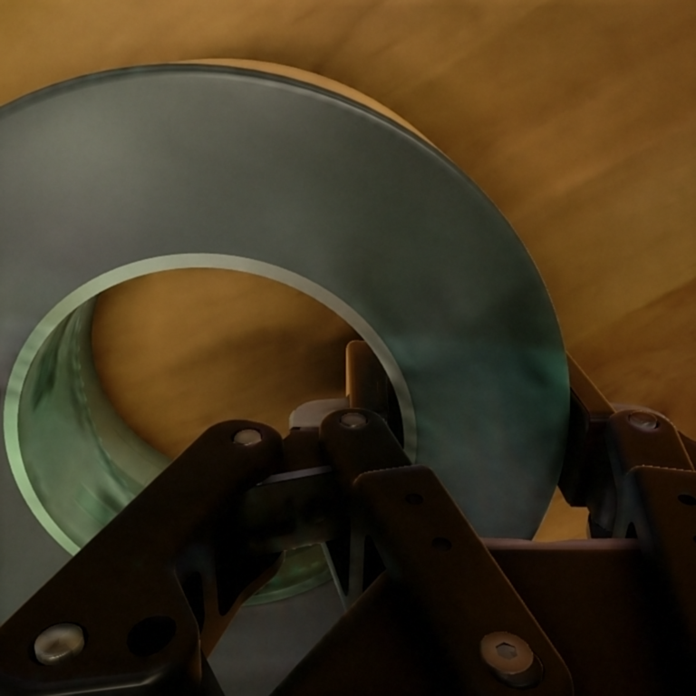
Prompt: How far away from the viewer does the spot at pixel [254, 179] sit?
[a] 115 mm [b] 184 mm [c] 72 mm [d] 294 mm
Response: [a]

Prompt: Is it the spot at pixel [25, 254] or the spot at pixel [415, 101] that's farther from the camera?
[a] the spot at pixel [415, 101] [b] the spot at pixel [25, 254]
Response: [a]

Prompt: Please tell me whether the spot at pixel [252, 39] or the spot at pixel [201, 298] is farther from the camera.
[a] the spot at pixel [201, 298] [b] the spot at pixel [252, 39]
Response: [a]

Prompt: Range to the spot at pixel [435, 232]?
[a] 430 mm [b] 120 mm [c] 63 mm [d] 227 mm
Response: [b]

